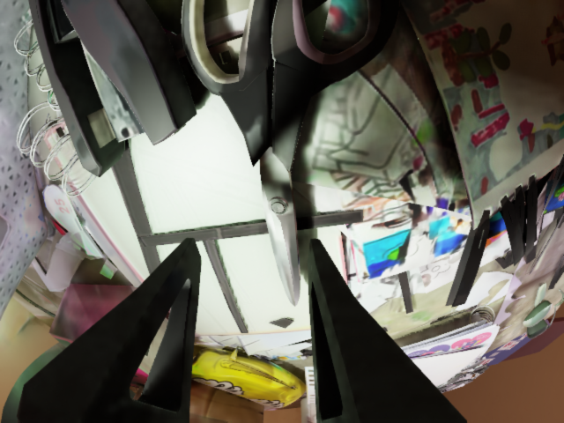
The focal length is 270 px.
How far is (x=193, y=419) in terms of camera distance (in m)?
0.302

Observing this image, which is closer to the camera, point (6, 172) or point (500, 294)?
point (6, 172)

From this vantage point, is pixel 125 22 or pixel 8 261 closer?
pixel 125 22

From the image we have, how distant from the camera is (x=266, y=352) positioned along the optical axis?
263 millimetres

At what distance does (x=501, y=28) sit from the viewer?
0.069m

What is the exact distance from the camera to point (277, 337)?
0.780 ft

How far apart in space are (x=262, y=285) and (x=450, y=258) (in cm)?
14.4

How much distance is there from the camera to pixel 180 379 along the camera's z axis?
0.245 feet

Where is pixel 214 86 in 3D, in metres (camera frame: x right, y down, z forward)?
(-0.026, -0.047, 0.092)

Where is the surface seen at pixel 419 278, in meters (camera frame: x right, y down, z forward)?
(0.110, 0.054, 0.191)

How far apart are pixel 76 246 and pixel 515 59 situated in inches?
12.17

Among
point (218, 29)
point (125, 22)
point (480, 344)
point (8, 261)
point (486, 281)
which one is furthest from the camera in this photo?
point (480, 344)

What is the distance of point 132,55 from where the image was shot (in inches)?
2.83

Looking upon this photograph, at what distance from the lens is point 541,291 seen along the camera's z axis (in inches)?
8.17

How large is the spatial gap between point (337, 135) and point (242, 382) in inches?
11.21

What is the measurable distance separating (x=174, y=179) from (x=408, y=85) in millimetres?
123

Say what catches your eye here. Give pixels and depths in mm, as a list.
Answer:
- yellow pencil case [211, 371]: 249 mm
- black stapler [124, 43]: 69 mm
- black handled scissors [252, 109]: 96 mm
- blue picture page [384, 250]: 159 mm

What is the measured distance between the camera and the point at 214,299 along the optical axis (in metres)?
0.199
